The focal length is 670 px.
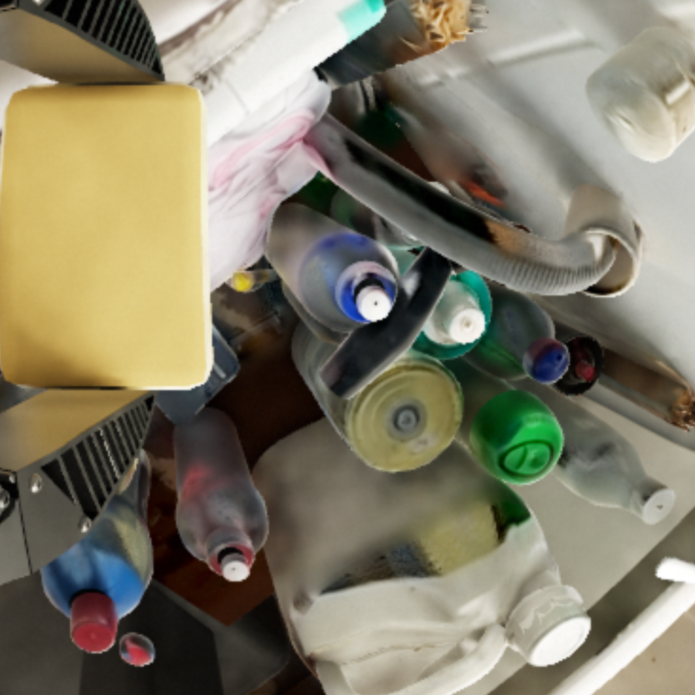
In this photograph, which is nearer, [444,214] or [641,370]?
[444,214]

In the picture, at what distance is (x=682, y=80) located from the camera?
19.7 cm

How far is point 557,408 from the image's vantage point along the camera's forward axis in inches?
20.68

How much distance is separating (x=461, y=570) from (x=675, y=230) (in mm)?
236

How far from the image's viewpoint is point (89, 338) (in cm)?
15.4

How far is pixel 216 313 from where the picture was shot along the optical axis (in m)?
0.564

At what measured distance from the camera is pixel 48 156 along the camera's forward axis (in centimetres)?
14.4

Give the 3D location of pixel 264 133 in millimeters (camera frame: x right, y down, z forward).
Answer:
(-46, -114, 343)

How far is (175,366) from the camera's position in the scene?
0.161 m

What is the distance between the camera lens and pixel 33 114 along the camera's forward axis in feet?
0.464

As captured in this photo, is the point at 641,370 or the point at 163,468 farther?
the point at 163,468

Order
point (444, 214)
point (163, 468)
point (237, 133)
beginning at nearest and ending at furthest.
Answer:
point (444, 214) < point (237, 133) < point (163, 468)

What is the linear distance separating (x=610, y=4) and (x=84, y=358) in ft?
0.752

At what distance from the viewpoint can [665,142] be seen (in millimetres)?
204

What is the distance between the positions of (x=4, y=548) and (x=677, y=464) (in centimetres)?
50.3

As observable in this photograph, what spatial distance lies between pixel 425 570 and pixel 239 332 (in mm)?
273

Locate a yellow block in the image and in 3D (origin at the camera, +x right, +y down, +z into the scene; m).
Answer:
(141, 169), at (-0.050, -0.042, 0.151)

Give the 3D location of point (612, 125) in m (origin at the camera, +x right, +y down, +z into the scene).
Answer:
(0.098, -0.081, 0.223)
